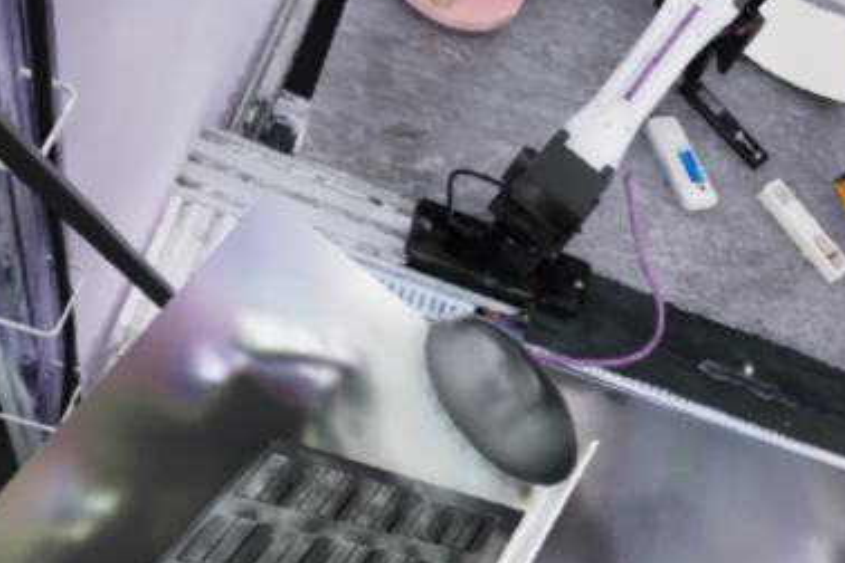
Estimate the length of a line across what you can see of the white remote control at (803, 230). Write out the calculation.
Physical size ≈ 15.0 cm
Edge pixels: (766, 185), (842, 276)
Size in the image = √((842 − 766)² + (276 − 185)²) = 119 px
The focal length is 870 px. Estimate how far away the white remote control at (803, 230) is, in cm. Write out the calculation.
Distance from the camera = focal length × physical size / size in the image = 870 × 15.0 / 119 = 109.7 cm
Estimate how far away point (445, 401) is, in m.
0.413
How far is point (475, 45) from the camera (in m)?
1.043
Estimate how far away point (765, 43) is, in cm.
126.3
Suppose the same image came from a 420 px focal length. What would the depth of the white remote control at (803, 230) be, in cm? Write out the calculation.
Distance from the camera = focal length × physical size / size in the image = 420 × 15.0 / 119 = 52.9 cm
